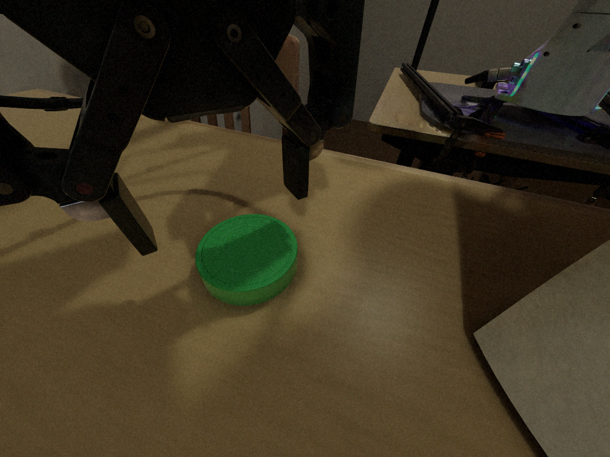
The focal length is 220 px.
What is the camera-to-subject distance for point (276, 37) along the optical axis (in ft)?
0.279

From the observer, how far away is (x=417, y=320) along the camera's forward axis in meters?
0.143

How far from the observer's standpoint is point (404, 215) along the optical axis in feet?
0.711

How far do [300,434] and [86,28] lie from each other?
16.5 centimetres

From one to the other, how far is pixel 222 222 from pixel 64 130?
343mm

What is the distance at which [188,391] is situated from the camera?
11.2cm

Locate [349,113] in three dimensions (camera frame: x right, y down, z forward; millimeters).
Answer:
(24, -63, 123)

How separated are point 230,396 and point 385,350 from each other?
87 mm

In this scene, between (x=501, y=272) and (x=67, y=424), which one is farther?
(x=501, y=272)

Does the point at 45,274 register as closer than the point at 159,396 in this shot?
No

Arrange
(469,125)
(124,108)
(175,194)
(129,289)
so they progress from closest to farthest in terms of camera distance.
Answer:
(124,108) → (129,289) → (175,194) → (469,125)

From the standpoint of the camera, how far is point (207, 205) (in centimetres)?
21.4

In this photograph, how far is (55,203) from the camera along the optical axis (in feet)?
0.680

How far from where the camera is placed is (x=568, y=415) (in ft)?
0.295

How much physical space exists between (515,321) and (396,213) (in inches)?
4.81

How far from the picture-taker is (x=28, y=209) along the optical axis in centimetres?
20.1

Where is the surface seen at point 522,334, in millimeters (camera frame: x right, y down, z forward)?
(106, 52, 109)
